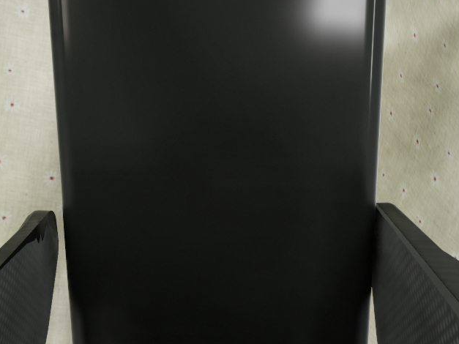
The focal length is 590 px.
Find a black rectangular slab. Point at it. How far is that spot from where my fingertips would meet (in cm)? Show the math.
Where the fingertips would meet: pixel (218, 264), depth ≈ 14.7 cm
Black rectangular slab: pixel (249, 124), depth ≈ 13.0 cm
Forward = object depth - fingertip depth = 13.0 - 14.7 = -1.7 cm
Right of the fingertips ≈ 0.7 cm
Down from the fingertips ≈ -3.4 cm
Total distance = √(forward² + right² + down²) = √((-1.7)² + 0.7² + (-3.4)²) = 3.9 cm
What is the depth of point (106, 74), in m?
0.128
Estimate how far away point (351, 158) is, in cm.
13.2
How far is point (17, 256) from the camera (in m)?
0.120
